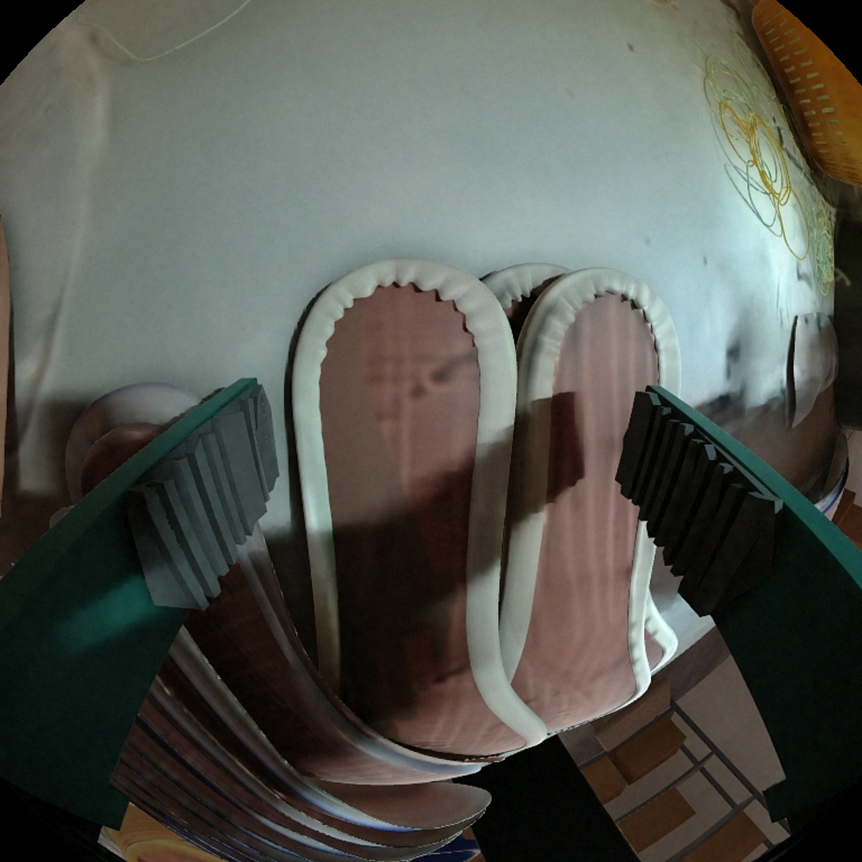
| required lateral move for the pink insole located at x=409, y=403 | left |
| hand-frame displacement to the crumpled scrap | right: 10.0 inches, up: 0.9 inches and forward: 4.0 inches |
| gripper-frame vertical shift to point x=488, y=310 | up: 0.9 inches |
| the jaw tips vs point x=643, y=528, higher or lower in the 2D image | higher |
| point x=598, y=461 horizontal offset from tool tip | right: 1.6 inches |
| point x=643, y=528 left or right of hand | right |
